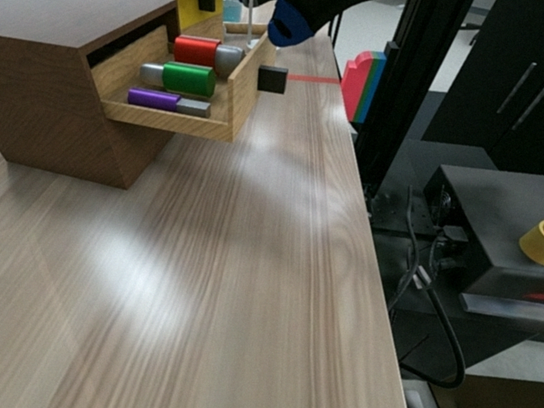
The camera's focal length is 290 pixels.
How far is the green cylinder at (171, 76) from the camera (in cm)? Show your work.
True size: about 6.6 cm
Opposite edges: (139, 72), (215, 83)
Size in pixels = sqrt((215 - 139)^2 + (83 - 72)^2) = 77 px
Depth = focal length * true size / size in pixels = 290 * 6.6 / 77 = 24.9 cm
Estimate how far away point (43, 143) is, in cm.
27.0
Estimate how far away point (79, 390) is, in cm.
17.0
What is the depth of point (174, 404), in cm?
16.7
